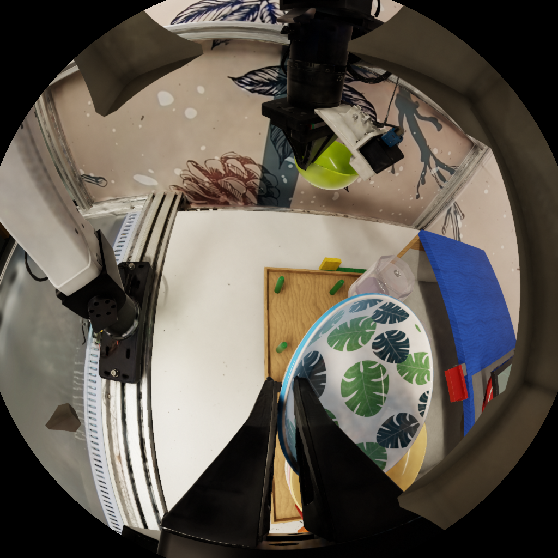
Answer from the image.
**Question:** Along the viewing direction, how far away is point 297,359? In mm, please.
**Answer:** 84 mm

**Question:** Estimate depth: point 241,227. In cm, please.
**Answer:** 40.7 cm

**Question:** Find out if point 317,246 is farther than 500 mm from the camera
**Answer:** no

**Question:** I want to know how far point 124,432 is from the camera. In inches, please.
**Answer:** 7.6 in

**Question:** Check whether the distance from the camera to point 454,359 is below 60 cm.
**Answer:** yes

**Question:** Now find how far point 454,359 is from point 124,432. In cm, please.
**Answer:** 63.5 cm

